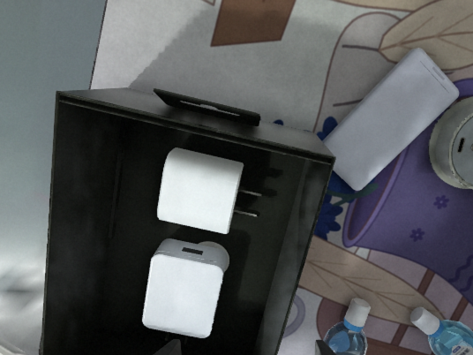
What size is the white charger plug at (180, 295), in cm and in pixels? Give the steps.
Physical size: about 5.8 cm
Edge pixels: (173, 332), (192, 243)
Apparent size = sqrt((192 - 173)^2 + (332 - 243)^2) = 91 px
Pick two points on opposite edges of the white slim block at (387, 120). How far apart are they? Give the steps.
Physical size: about 8.0 cm
Edge pixels: (336, 172), (439, 68)
Apparent size = sqrt((439 - 336)^2 + (172 - 68)^2) = 146 px
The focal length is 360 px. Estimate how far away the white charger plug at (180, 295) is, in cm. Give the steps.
Distance = focal length * physical size / apparent size = 360 * 5.8 / 91 = 22.9 cm
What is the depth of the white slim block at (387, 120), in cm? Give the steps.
Distance = focal length * physical size / apparent size = 360 * 8.0 / 146 = 19.7 cm
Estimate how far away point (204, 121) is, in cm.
15.7
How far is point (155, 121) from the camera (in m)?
0.15
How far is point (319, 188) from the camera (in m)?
0.16
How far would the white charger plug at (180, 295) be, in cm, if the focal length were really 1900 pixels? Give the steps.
Distance = focal length * physical size / apparent size = 1900 * 5.8 / 91 = 121.1 cm
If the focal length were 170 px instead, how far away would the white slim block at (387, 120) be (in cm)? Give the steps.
Distance = focal length * physical size / apparent size = 170 * 8.0 / 146 = 9.3 cm
